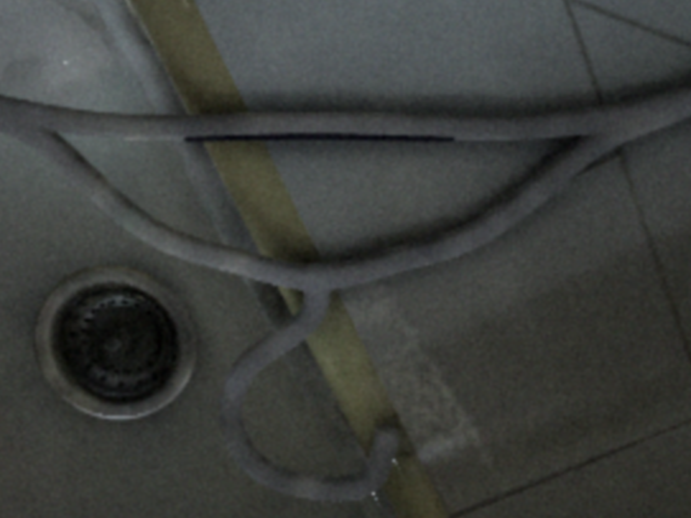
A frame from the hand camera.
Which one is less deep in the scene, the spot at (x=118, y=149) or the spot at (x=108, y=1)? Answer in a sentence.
Of the spot at (x=118, y=149) and the spot at (x=108, y=1), the lower depth value goes to the spot at (x=108, y=1).
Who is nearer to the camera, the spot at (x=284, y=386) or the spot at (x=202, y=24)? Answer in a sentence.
Looking at the spot at (x=284, y=386) and the spot at (x=202, y=24), the camera sits closer to the spot at (x=202, y=24).
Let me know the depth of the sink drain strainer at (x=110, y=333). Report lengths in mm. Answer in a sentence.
The camera sees the sink drain strainer at (x=110, y=333) at a depth of 416 mm.
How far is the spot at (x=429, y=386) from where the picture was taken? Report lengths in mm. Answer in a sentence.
The depth of the spot at (x=429, y=386) is 233 mm.
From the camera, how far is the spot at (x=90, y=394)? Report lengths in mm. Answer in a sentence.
The range from the camera to the spot at (x=90, y=394) is 409 mm.
